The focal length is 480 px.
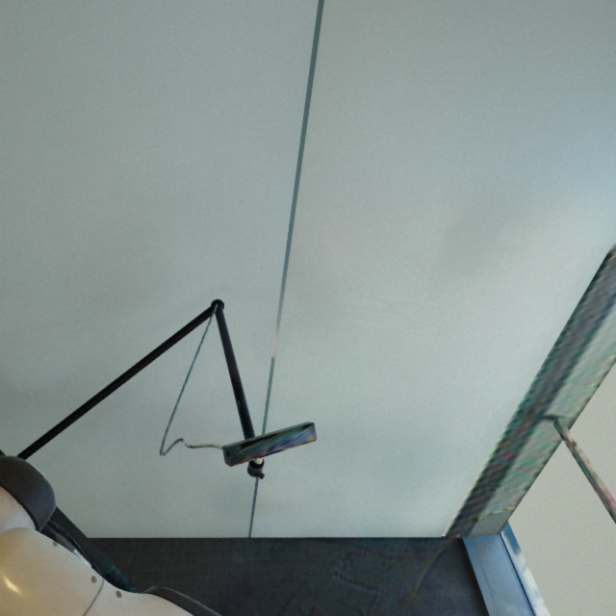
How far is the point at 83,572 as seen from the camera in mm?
459

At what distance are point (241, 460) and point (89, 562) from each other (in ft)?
0.883

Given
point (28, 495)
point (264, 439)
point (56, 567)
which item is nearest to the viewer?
point (56, 567)

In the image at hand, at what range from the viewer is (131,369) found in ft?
4.208

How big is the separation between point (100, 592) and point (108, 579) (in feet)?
2.611

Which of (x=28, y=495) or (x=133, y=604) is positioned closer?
(x=133, y=604)

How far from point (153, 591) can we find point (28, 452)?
3.085ft

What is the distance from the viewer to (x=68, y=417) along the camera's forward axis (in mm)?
1265

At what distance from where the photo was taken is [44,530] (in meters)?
1.180

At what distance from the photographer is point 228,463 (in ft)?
2.649

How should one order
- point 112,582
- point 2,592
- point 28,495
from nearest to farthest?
point 2,592, point 28,495, point 112,582

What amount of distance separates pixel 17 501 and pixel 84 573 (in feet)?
0.388

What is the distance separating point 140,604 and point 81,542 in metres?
0.843

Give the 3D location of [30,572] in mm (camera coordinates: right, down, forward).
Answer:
(-248, 236, 424)

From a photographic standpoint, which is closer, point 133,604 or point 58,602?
point 58,602

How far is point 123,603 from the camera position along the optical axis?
46.6 cm

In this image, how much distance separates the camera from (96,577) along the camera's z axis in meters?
0.470

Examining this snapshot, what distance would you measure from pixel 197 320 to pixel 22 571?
90.2 cm

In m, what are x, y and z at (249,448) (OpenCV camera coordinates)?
(-0.101, 0.243, 0.824)

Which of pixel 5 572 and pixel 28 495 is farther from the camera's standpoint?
pixel 28 495

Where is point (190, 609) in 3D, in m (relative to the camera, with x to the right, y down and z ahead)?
(-0.126, 0.322, 0.507)

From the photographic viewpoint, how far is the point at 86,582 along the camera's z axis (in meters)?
0.451

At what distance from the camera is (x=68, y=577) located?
0.442 m
